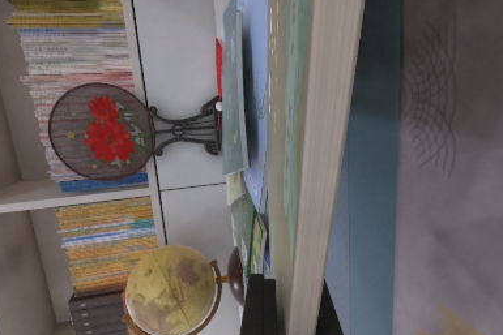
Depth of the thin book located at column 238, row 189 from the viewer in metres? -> 0.452
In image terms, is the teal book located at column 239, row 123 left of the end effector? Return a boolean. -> True
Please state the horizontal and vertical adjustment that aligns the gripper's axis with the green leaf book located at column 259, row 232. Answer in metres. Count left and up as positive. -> +0.012, -0.177
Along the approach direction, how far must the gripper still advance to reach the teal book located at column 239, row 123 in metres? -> 0.264
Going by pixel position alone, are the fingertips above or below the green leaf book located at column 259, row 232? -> Below
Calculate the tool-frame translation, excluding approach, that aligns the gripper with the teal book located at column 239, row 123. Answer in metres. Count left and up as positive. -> +0.032, -0.024
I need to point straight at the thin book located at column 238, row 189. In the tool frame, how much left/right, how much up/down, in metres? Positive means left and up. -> +0.042, -0.140
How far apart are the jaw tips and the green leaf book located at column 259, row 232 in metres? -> 0.333
